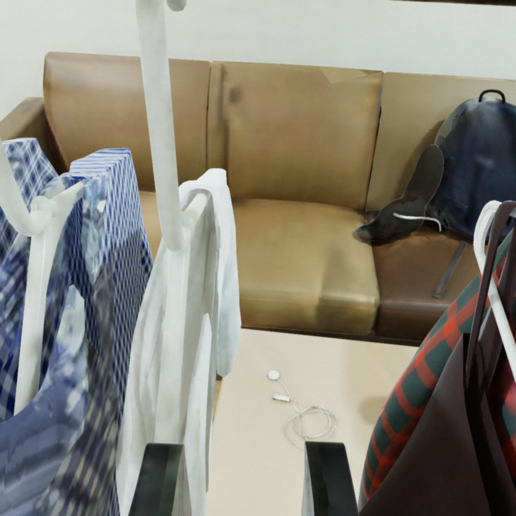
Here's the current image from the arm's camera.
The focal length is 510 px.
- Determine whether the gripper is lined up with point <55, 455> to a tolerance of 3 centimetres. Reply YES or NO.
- NO
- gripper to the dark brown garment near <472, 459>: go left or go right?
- Right
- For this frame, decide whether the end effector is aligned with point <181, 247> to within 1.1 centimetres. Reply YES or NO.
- NO
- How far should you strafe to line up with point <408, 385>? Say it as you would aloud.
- Right fifteen centimetres
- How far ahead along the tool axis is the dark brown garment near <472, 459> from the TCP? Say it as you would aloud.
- Seventeen centimetres
